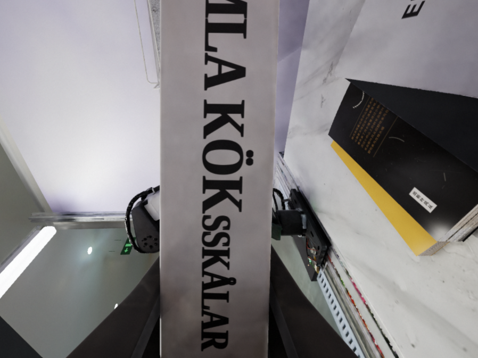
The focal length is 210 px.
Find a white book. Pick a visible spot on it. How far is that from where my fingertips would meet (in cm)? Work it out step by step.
Where the fingertips would meet: pixel (218, 251), depth ~ 9.9 cm
White book: pixel (214, 271), depth ~ 6.5 cm
Forward = object depth - fingertip depth = 6.5 - 9.9 = -3.4 cm
Right of the fingertips ~ 0.0 cm
Down from the fingertips ~ -0.8 cm
Total distance = sqrt(forward**2 + right**2 + down**2) = sqrt((-3.4)**2 + 0.0**2 + (-0.8)**2) = 3.5 cm
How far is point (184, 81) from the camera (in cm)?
6.2
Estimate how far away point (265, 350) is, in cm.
6.6
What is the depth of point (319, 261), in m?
0.44
